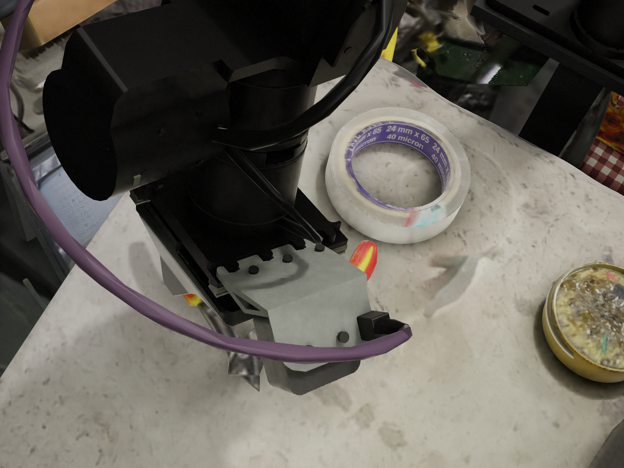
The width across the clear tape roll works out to 101 mm.
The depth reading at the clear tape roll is 619 mm.
